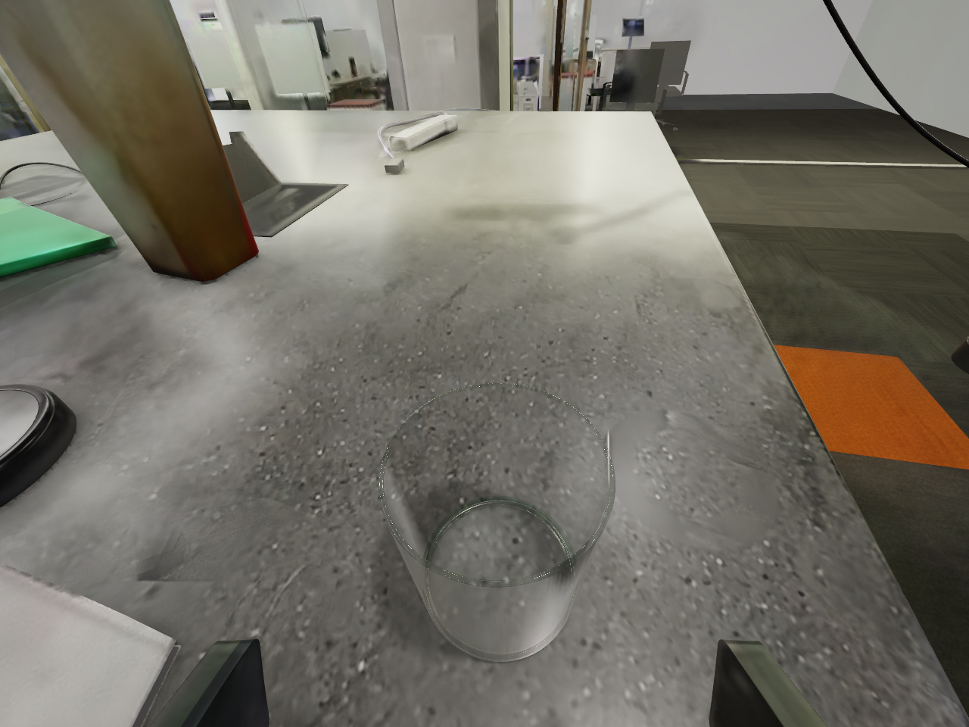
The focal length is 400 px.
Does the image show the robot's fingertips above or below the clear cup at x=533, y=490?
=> below
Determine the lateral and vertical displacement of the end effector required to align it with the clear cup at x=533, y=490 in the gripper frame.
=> 2 cm to the right and 3 cm down
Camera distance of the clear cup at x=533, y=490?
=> 21 cm
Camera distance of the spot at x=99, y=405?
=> 30 cm
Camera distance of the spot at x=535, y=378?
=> 30 cm
